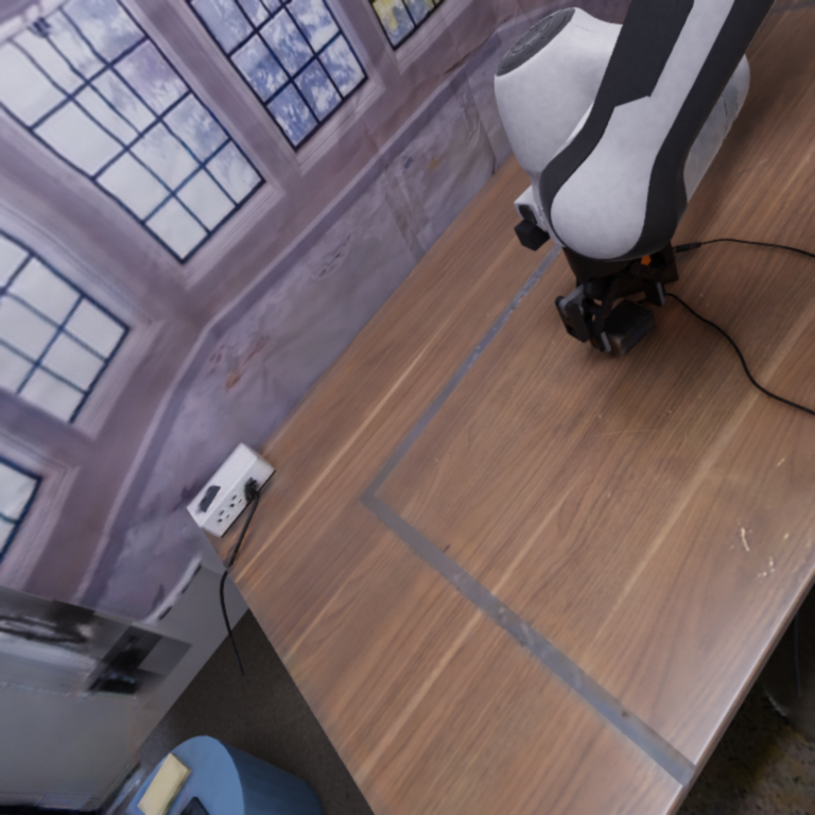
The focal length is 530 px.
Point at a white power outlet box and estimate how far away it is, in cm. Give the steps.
Location: (230, 493)
Opposite edges: (200, 527), (260, 455)
Apparent size = √((260 - 200)² + (527 - 455)²) = 94 px
Physical size ≈ 14.2 cm
Distance from the camera = focal length · physical size / apparent size = 530 · 14.2 / 94 = 80.1 cm
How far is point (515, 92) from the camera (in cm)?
40.8
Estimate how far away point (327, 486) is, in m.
0.788
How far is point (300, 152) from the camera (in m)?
0.777
